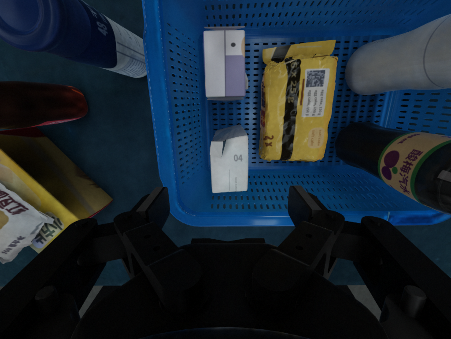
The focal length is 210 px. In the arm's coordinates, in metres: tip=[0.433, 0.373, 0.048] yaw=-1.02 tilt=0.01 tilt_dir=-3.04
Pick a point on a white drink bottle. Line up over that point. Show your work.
White drink bottle: pixel (364, 74)
Where the gripper would land: (228, 165)
Offset right in the image: about 0.163 m
Offset up in the image: about 0.092 m
Image right, in the arm's axes = (cos(yaw), sin(yaw)) = (cos(-1.02), sin(-1.02)) = (0.523, -0.852)
Image up, in the arm's axes = (-sin(yaw), cos(yaw)) = (0.852, 0.523)
Move = offset right * image right + offset up * image up = 0.163 * (0.523, -0.852) + 0.092 * (0.852, 0.523) = (0.164, -0.091) m
Goal = tip + move = (0.433, 0.373) + (0.164, -0.091) = (0.597, 0.282) m
Length of the move = sqrt(0.164^2 + (-0.091)^2) = 0.188 m
Lined up already (within 0.02 m)? 0.188 >= 0.02, so no
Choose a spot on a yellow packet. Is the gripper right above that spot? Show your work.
Yellow packet: pixel (291, 118)
Where the gripper would land: (228, 165)
Offset right in the image: about 0.078 m
Offset up in the image: about 0.043 m
Image right, in the arm's axes = (cos(yaw), sin(yaw)) = (cos(-1.02), sin(-1.02)) = (0.523, -0.852)
Image up, in the arm's axes = (-sin(yaw), cos(yaw)) = (0.852, 0.523)
Move = offset right * image right + offset up * image up = 0.078 * (0.523, -0.852) + 0.043 * (0.852, 0.523) = (0.077, -0.044) m
Goal = tip + move = (0.433, 0.373) + (0.077, -0.044) = (0.510, 0.329) m
Length of the move = sqrt(0.077^2 + (-0.044)^2) = 0.089 m
Lined up (within 0.02 m)? 0.089 >= 0.02, so no
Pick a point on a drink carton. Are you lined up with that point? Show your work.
Drink carton: pixel (229, 75)
Where the gripper would land: (228, 165)
Offset right in the image: about 0.001 m
Offset up in the image: about 0.090 m
Image right, in the arm's axes = (cos(yaw), sin(yaw)) = (cos(-1.02), sin(-1.02)) = (0.523, -0.852)
Image up, in the arm's axes = (-sin(yaw), cos(yaw)) = (0.852, 0.523)
Move = offset right * image right + offset up * image up = 0.001 * (0.523, -0.852) + 0.090 * (0.852, 0.523) = (0.077, 0.046) m
Goal = tip + move = (0.433, 0.373) + (0.077, 0.046) = (0.510, 0.419) m
Length of the move = sqrt(0.077^2 + 0.046^2) = 0.090 m
Lined up (within 0.02 m)? 0.090 >= 0.02, so no
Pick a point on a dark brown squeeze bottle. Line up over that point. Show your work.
Dark brown squeeze bottle: pixel (32, 97)
Where the gripper would land: (228, 165)
Offset right in the image: about -0.209 m
Offset up in the image: about 0.071 m
Image right, in the arm's axes = (cos(yaw), sin(yaw)) = (cos(-1.02), sin(-1.02)) = (0.523, -0.852)
Image up, in the arm's axes = (-sin(yaw), cos(yaw)) = (0.852, 0.523)
Move = offset right * image right + offset up * image up = -0.209 * (0.523, -0.852) + 0.071 * (0.852, 0.523) = (-0.049, 0.215) m
Goal = tip + move = (0.433, 0.373) + (-0.049, 0.215) = (0.384, 0.588) m
Length of the move = sqrt((-0.049)^2 + 0.215^2) = 0.221 m
Lined up already (within 0.02 m)? 0.221 >= 0.02, so no
